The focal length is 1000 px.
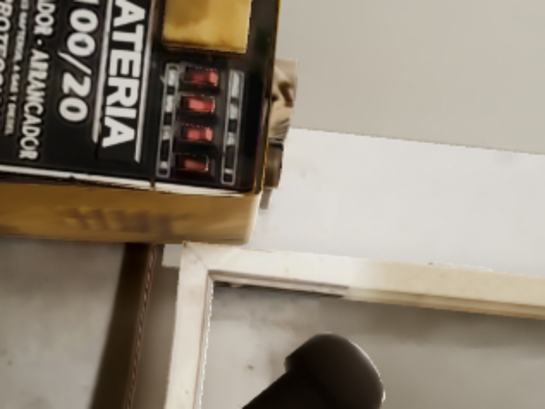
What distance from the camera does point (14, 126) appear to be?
756mm

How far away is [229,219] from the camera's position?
0.829m

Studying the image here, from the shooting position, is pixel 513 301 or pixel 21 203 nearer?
pixel 21 203

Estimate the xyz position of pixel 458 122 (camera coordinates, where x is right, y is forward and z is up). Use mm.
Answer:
(185, 1037, 81)

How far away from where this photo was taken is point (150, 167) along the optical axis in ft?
2.486

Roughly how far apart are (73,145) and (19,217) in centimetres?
12.6

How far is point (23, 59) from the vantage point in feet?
2.521

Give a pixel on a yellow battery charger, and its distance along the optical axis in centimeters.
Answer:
(98,42), 77.7 centimeters

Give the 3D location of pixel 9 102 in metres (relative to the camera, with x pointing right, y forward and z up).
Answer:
(-0.202, 0.760, 0.079)

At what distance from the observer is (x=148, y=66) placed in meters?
0.776

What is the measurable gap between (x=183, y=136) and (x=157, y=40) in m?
0.082

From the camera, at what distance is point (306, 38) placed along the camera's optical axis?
1057 millimetres

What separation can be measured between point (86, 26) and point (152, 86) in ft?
0.231

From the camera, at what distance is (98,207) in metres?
0.803

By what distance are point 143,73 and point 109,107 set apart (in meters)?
0.038

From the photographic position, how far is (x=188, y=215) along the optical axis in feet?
2.678

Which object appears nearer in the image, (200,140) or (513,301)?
(200,140)

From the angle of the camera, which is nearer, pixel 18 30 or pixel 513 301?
pixel 18 30
